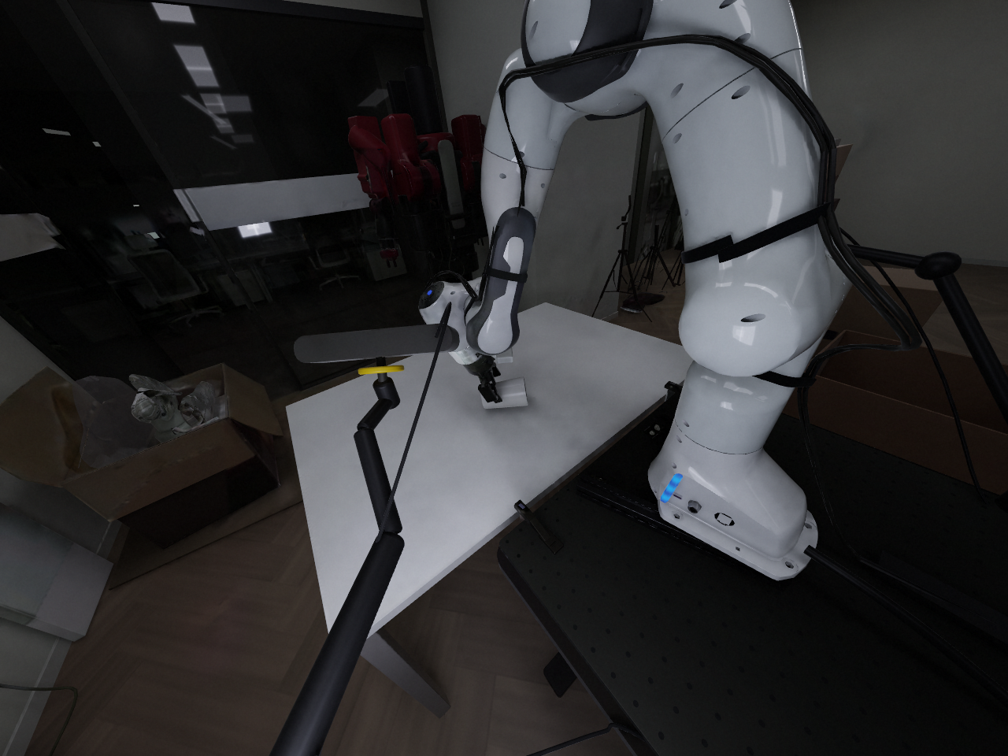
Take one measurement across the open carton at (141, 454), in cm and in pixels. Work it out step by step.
Physical span ≈ 77.5 cm
Edge pixels: (140, 375), (143, 536)
Span in the image = √((143 - 140)² + (536 - 375)²) = 161 px
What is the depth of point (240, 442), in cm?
141.2
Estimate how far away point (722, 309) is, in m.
0.257
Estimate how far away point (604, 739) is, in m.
0.816
